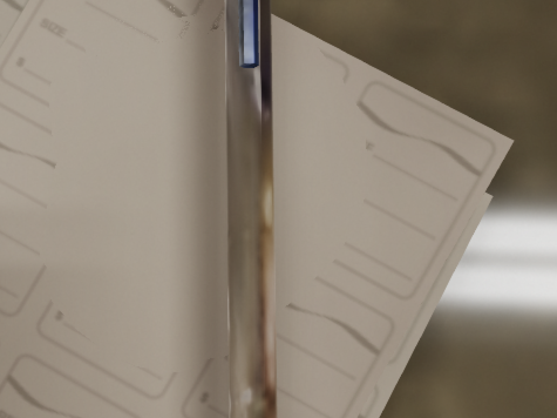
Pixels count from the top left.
Distance, the blue pen cap @ [246, 1] to the spot at [104, 291] in cm? Digits only.
6.0

Measured from the camera, is the spot at [104, 291] farther than the spot at [258, 383]? (yes/no)
yes

Give me the depth of the blue pen cap @ [246, 1]. (in cm) Digits only.
11.3

i need the depth for the spot at [190, 334]
(in cm) Digits only.
13.1

